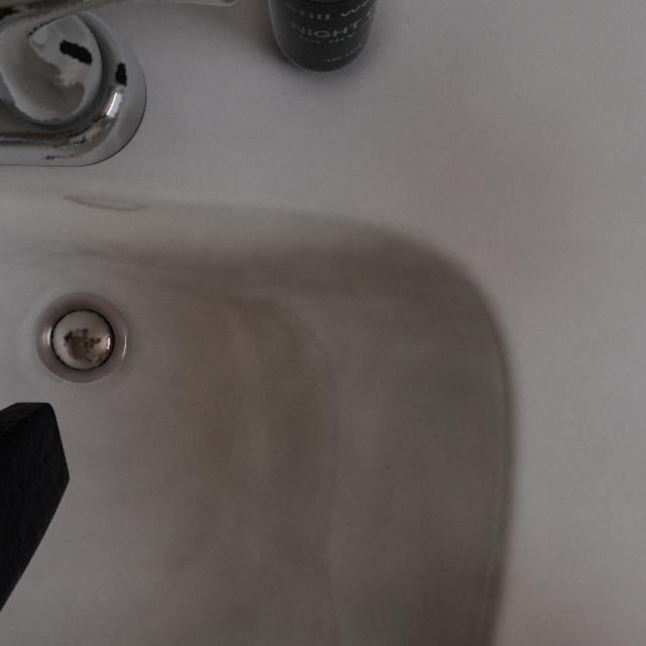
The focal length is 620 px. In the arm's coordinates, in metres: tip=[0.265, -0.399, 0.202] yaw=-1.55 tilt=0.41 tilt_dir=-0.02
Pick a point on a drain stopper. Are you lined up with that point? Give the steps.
Drain stopper: at (88, 334)
Spot straight below the gripper: (324, 334)
Error right in the image ≈ -0.135 m
Error up in the image ≈ -0.002 m
Image right, in the arm's axes = (cos(yaw), sin(yaw)) = (cos(-1.55), sin(-1.55)) = (0.021, -1.000)
Image up, in the arm's axes = (-sin(yaw), cos(yaw)) = (1.000, 0.021)
Move = error right × image right + error up × image up = -0.135 × (0.021, -1.000) + (-0.002) × (1.000, 0.021) = (-0.005, 0.135) m
New position = tip + move = (0.265, -0.399) + (-0.005, 0.135) = (0.260, -0.264) m
Length of the move = √((-0.005)² + 0.135²) = 0.135 m
Lined up (within 0.02 m)? 0.135 ≥ 0.02, so no
